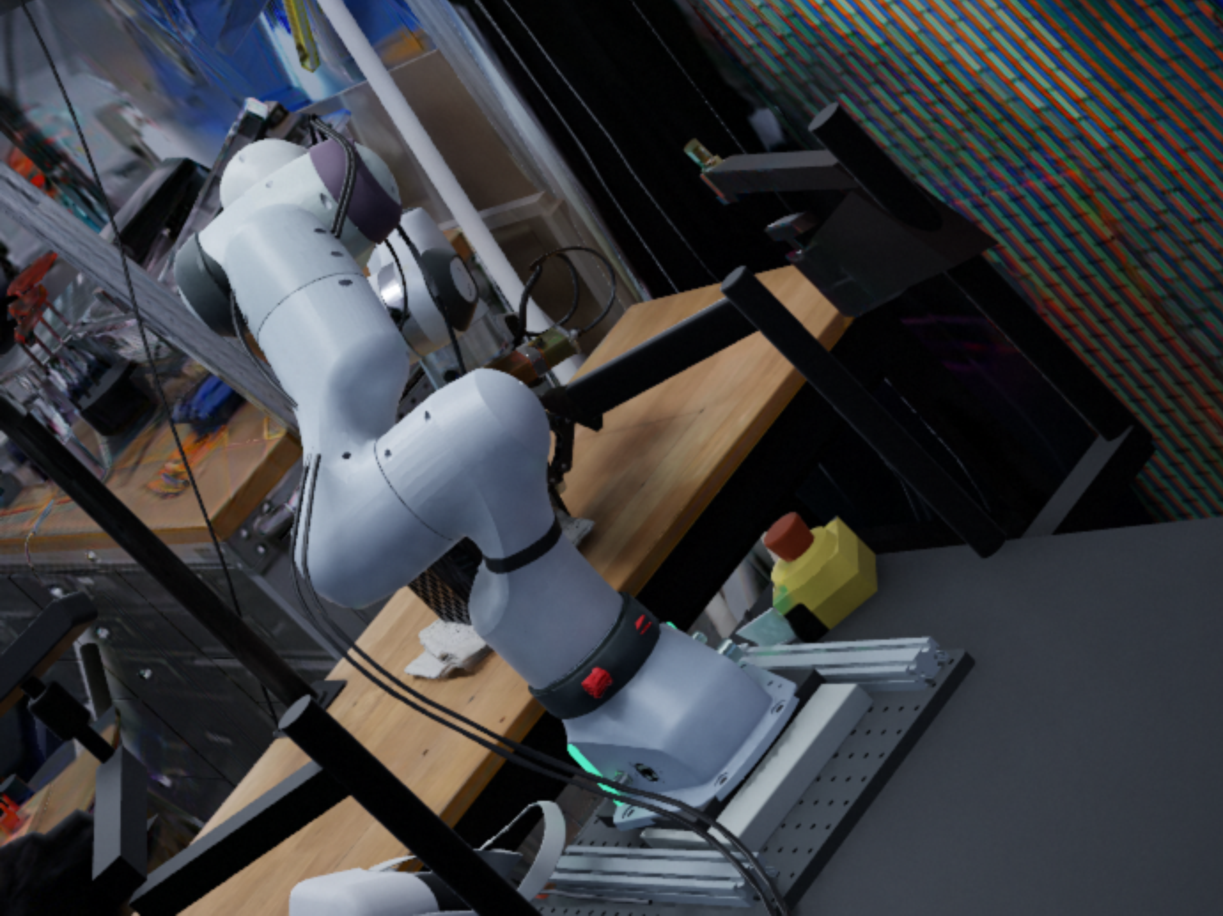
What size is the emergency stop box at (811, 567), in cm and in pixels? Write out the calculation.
Actual size: about 10.4 cm
Opposite edges: (774, 523), (849, 612)
Size in the image = sqrt((849 - 774)^2 + (612 - 523)^2) = 116 px
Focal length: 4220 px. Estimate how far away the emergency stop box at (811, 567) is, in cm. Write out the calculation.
Depth = focal length * actual size / size in the image = 4220 * 10.4 / 116 = 378.3 cm
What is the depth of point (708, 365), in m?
4.35
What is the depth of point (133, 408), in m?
5.82
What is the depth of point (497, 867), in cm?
360.4
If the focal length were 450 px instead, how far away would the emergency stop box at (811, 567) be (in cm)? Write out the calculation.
Depth = focal length * actual size / size in the image = 450 * 10.4 / 116 = 40.3 cm
